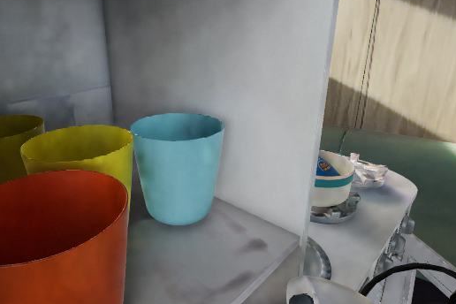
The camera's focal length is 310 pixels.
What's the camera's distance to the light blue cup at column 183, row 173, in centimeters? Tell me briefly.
Depth: 23.5 cm.
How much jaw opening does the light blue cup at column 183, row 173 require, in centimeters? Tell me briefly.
Just about 6.5 cm.
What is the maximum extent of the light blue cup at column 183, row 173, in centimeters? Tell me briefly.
Around 10.4 cm long.
